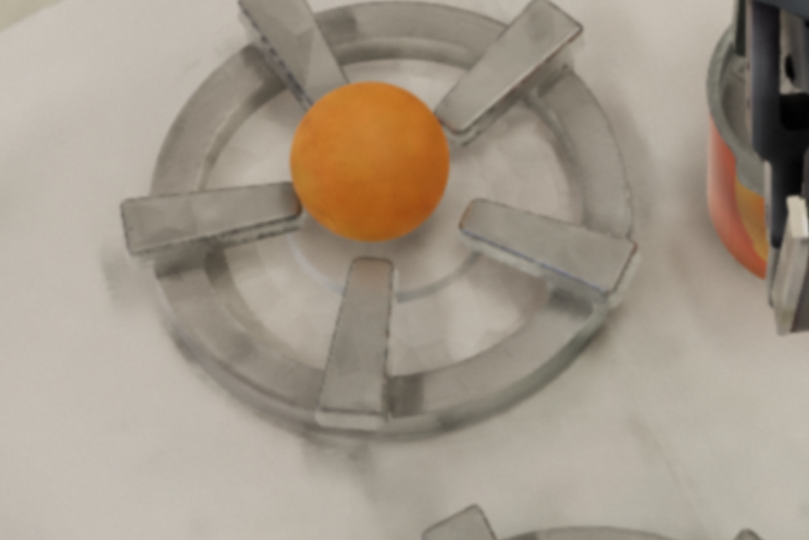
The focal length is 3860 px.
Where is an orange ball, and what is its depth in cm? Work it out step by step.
Location: (398, 179)
Endpoints: (289, 161), (449, 161)
Size in pixels = 449 − 289 = 160 px
Physical size ≈ 4.2 cm
Distance = focal length × physical size / size in pixels = 3860 × 4.2 / 160 = 101.3 cm
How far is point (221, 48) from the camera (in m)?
1.085
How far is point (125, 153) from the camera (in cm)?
106.8
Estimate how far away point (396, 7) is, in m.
1.080
